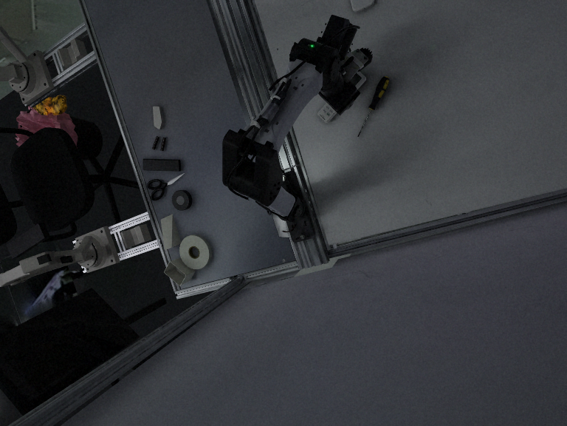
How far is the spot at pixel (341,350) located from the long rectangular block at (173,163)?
around 84.3 cm

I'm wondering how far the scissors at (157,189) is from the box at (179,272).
around 28.8 cm

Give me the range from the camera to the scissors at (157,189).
around 113.5 cm

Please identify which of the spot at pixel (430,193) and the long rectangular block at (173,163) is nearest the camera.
the spot at pixel (430,193)

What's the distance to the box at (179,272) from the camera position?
around 115.8 cm

